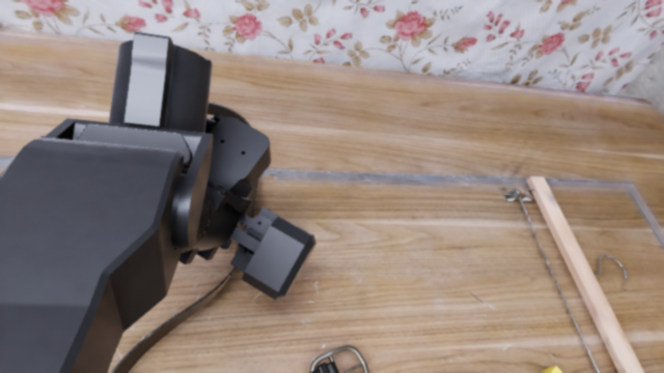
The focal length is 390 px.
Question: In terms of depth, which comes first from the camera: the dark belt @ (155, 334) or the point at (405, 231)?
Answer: the dark belt @ (155, 334)

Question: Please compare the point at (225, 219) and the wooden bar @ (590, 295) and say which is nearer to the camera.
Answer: the point at (225, 219)

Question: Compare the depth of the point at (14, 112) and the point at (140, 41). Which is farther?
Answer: the point at (14, 112)

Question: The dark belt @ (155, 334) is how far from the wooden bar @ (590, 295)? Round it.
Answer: about 56 centimetres

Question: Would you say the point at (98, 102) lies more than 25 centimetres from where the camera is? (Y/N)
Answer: Y

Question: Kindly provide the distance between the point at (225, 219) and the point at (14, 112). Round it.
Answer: about 45 centimetres

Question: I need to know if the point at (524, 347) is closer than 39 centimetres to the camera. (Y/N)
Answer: N

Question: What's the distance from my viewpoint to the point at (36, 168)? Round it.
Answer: about 15 centimetres

